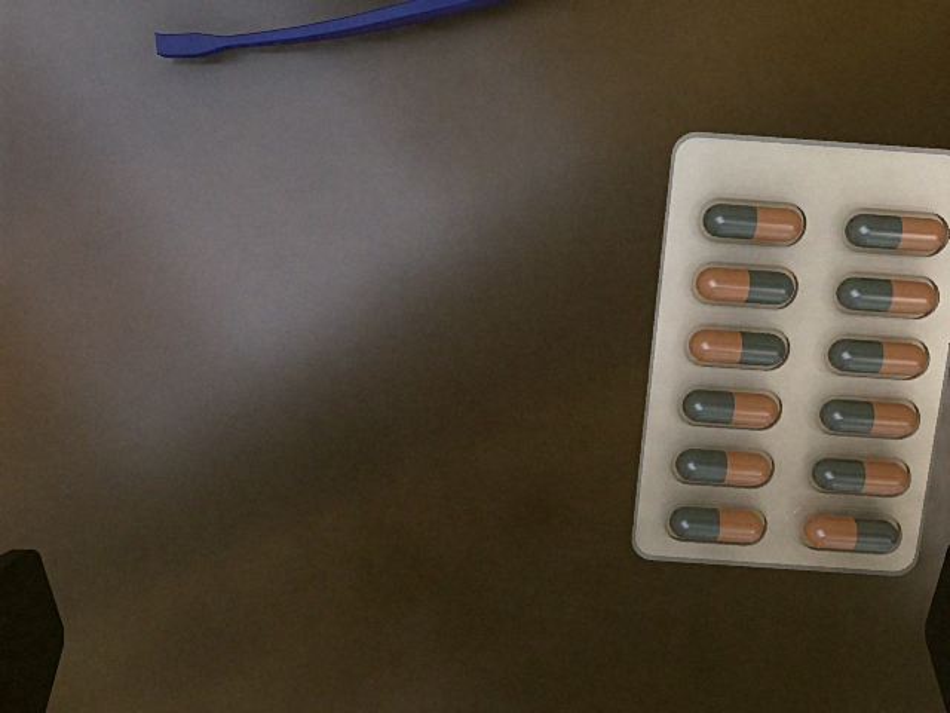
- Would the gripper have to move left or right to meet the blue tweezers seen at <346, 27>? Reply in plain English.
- Horizontally, the blue tweezers seen at <346, 27> is offset from the gripper to the left.
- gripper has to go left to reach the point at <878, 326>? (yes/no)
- no
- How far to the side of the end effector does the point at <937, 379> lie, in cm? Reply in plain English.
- With respect to the gripper tips, the lateral displacement of the point at <937, 379> is 8.8 centimeters right.
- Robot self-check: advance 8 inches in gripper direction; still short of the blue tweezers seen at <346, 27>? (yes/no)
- no
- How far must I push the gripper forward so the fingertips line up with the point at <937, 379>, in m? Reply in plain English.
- The along-axis distance from the fingertips to the point at <937, 379> works out to 0.083 meters.
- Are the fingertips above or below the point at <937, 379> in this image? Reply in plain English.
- The fingertips appear below the point at <937, 379> in the image.
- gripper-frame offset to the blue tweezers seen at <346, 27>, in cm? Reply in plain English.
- The TCP reaches the blue tweezers seen at <346, 27> after a tool-frame translation of 2.5 centimeters left, 4.1 centimeters up and 9.5 centimeters forward.
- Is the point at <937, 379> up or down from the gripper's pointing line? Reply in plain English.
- In the end effector's frame, the vertical direction toward the point at <937, 379> is down.
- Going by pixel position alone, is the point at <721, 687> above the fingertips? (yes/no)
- No.
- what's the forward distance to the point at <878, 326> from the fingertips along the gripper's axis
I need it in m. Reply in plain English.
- The point at <878, 326> lies ahead of the gripper tips, along the gripper axis, by 0.086 meters.
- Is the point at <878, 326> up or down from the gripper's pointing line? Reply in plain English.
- In the tool frame, pointing straight at the point at <878, 326> requires the gripper to move down.
